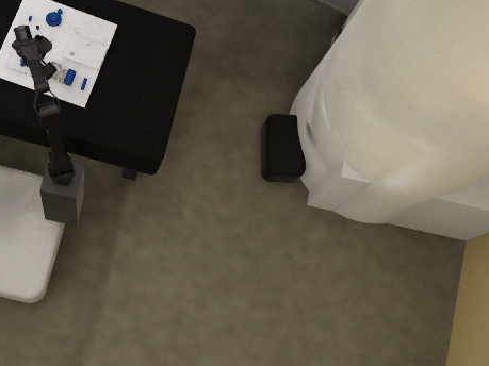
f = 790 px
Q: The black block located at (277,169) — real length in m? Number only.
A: 0.34
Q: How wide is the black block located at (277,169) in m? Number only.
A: 0.20
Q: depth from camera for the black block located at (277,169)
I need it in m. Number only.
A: 3.77
